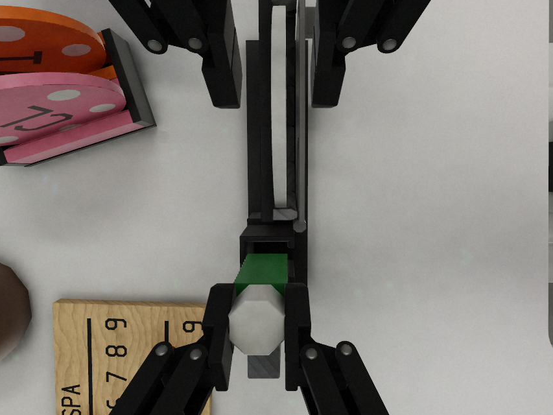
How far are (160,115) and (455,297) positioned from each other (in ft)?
0.863

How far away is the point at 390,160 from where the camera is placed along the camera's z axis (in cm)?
26.0

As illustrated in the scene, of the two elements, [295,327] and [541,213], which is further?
[541,213]

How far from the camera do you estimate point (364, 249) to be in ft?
0.880

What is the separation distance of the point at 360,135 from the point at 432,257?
10.8cm

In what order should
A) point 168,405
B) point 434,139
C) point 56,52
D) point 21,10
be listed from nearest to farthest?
1. point 168,405
2. point 21,10
3. point 56,52
4. point 434,139

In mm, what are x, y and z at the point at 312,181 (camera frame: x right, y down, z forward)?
(27, -20, 264)

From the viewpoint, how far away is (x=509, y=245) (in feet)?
0.867

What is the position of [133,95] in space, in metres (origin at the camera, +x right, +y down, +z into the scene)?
(-0.093, -0.073, 0.234)

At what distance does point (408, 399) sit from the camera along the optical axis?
28.0 cm

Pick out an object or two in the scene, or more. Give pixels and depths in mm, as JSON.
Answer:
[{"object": "green vial", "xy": [259, 306], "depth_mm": 114}, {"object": "white disc", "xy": [280, 11], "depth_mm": 158}, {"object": "pink disc", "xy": [50, 98], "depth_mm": 185}]

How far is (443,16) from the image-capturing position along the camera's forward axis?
0.249m

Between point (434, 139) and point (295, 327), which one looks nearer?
point (295, 327)

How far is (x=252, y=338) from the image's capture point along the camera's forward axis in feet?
0.379

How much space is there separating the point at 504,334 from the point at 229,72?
29.3 centimetres

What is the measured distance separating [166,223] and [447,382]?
254 millimetres

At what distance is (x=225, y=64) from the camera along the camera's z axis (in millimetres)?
97

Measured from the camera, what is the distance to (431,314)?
0.892ft
